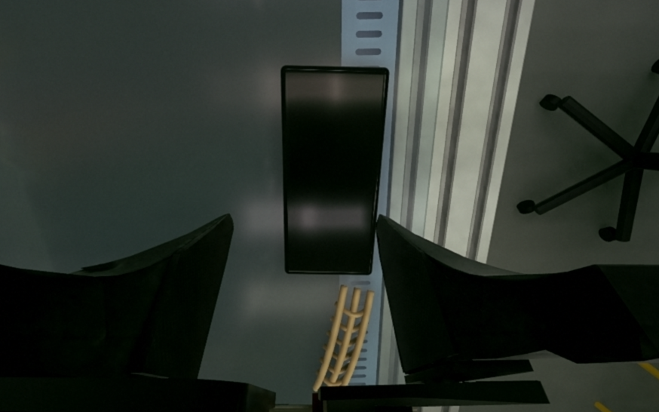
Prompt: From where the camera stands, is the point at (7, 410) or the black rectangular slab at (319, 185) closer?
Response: the point at (7, 410)

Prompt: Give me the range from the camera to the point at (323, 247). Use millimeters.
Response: 210 millimeters

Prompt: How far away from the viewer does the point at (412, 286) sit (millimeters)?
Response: 104 millimeters

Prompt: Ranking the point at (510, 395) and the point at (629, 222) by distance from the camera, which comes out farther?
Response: the point at (629, 222)

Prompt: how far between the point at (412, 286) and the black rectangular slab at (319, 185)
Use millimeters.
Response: 111 millimeters

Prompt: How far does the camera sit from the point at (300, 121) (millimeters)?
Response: 182 millimeters

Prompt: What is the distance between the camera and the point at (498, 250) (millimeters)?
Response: 1095 millimeters

